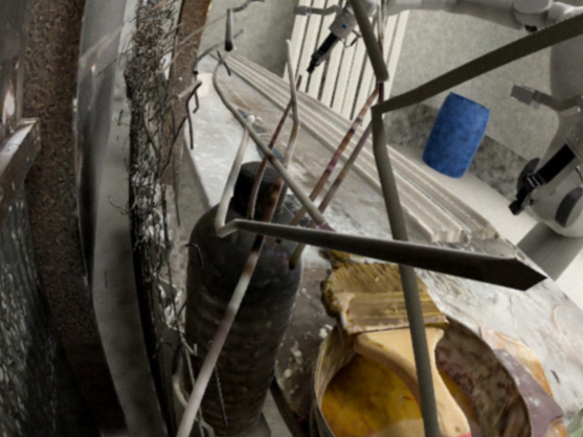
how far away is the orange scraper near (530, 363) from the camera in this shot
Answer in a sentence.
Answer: The orange scraper near (530, 363) is at a depth of 0.315 metres.
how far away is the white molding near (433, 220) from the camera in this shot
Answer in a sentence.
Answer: The white molding near (433, 220) is at a depth of 0.535 metres.
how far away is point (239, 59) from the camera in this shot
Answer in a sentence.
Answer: Point (239, 59) is at a depth of 1.774 metres.
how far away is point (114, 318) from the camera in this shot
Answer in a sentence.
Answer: Point (114, 318) is at a depth of 1.089 metres.
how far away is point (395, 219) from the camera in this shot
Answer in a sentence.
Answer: Point (395, 219) is at a depth of 0.033 metres.
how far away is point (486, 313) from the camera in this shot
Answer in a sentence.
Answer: Point (486, 313) is at a depth of 0.386 metres.
